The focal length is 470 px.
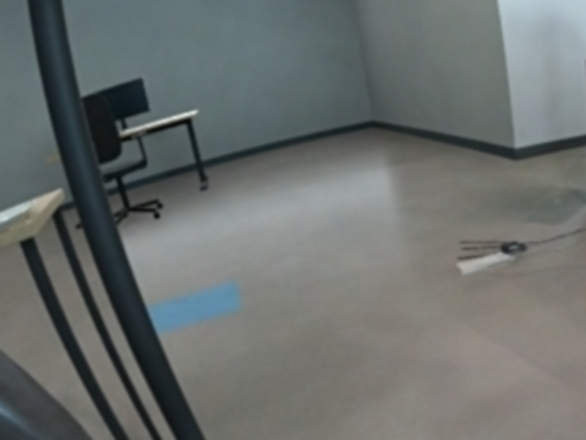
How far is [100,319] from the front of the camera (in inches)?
39.18

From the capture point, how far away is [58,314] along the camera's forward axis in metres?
0.677

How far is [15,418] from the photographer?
0.361 m

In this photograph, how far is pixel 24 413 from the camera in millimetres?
372

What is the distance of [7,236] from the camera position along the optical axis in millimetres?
616

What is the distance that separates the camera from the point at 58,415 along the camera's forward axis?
41.8 centimetres

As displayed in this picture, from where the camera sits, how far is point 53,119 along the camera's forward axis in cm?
18.3

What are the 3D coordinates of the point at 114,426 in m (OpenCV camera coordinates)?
(-0.330, 0.354, 0.742)

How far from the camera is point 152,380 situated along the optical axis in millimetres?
220

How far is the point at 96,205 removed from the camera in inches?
7.72
